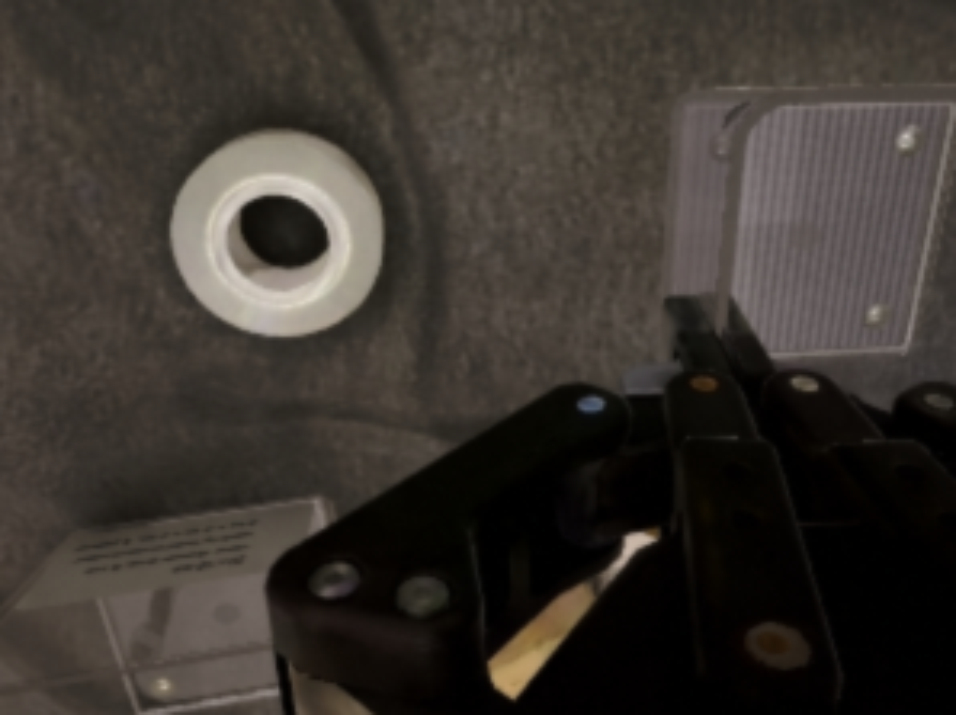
Would you mind estimating how wide the white tape at (245, 286) is? Use centimeters.
Answer: 5.3 cm
How far away does the white tape at (245, 286) sit from the point where this was shot? Use centimeters.
Answer: 21.4 cm
